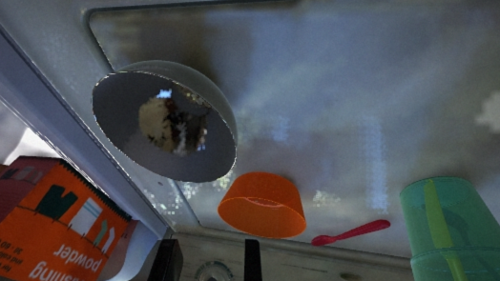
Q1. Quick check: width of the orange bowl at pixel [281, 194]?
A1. 9.9 cm.

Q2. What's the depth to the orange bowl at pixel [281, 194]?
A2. 25.9 cm.

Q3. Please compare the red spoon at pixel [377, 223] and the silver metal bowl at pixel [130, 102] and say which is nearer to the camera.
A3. The silver metal bowl.

